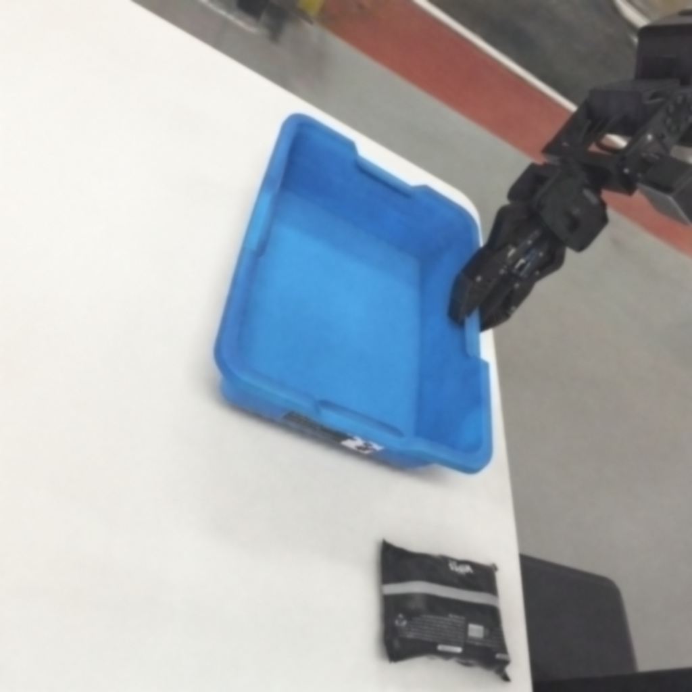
Prompt: The blue bin at 357,251 is how far from the camera (mm)? Number only.
Response: 629

Prompt: How far away does the black pouch at 442,624 sit from the point where this was shot (mm)? Number only.
Response: 425

Prompt: farther from camera: the surface at 238,551 or the surface at 130,239?
Response: surface at 130,239

Prompt: From where this photo was taken, how far away is the surface at 372,461 (mm)? Number only.
Response: 503

Prompt: Farther one, the surface at 73,302 or the surface at 496,500?
Response: surface at 496,500

Prompt: How far does the camera sit from the surface at 474,581 (mm)? Number only.
Response: 458

Prompt: What depth does the camera see the surface at 111,151 at (mm)? Number only.
Response: 523

